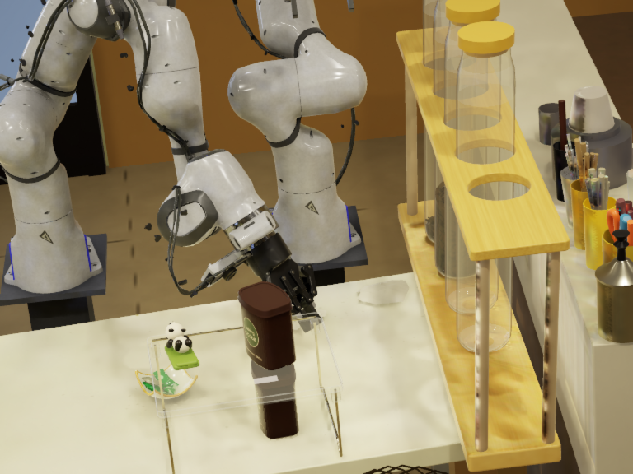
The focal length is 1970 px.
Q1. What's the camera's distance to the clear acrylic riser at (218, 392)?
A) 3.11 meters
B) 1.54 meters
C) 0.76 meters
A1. A

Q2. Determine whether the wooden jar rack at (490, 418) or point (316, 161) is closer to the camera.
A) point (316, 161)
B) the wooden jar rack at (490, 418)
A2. B

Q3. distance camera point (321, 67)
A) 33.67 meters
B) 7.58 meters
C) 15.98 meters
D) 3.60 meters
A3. D

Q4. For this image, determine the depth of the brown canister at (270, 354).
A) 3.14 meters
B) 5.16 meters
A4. A

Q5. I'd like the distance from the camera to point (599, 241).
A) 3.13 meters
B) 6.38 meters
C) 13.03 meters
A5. A

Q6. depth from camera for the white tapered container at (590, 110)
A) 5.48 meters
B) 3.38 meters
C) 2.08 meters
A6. B

